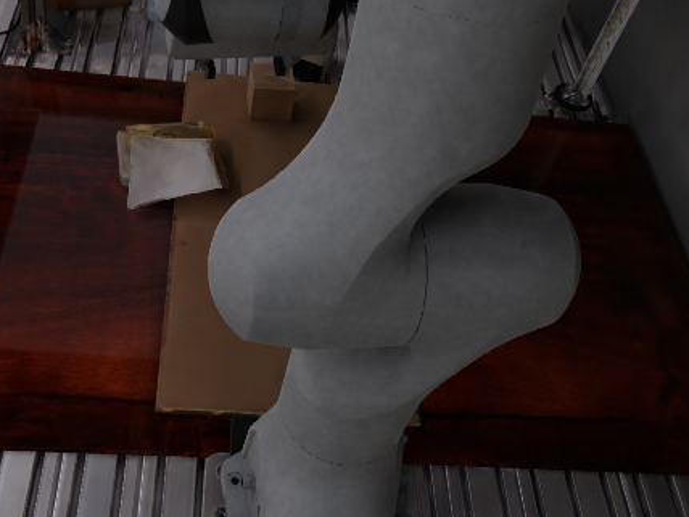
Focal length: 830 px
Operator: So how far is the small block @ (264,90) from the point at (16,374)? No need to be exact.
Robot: 20 inches
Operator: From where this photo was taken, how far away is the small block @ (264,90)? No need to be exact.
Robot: 45 inches
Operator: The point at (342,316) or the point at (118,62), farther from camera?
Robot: The point at (118,62)
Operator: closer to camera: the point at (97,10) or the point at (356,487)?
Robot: The point at (356,487)
